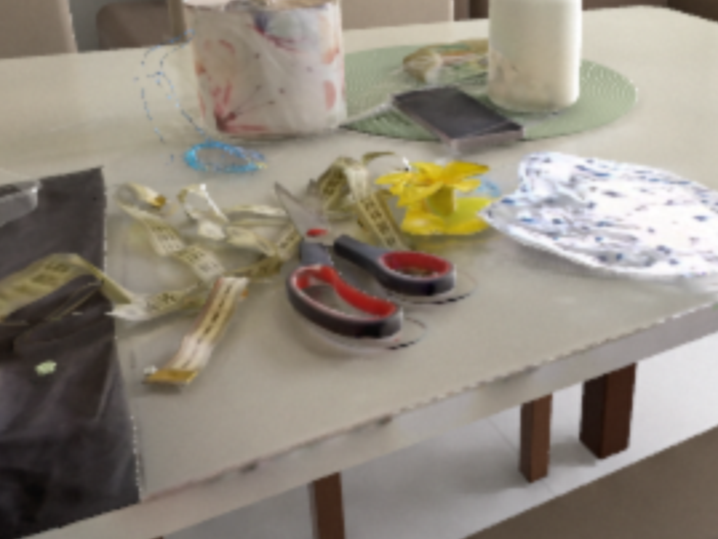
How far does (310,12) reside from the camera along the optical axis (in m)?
0.72

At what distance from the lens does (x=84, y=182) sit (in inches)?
25.57

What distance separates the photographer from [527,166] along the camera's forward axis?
1.862 feet

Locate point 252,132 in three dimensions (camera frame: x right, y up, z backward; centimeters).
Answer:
(-8.7, 12.2, -75.5)

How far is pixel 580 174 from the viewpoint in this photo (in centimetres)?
56.2

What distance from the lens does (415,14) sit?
57.02 inches

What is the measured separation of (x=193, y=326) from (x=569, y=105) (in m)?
0.48

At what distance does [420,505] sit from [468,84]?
0.81 m

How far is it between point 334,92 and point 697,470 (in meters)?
0.50

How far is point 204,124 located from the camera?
2.595 ft

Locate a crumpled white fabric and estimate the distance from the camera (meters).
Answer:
(572, 201), 0.556 meters

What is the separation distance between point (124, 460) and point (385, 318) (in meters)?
0.14

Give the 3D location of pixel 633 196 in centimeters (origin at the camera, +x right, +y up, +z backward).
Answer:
(19.4, 5.2, -55.9)

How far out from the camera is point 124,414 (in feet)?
1.40

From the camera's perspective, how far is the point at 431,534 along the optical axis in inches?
54.34

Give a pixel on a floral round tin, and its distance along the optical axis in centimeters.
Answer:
(241, 57), 72.4 centimeters
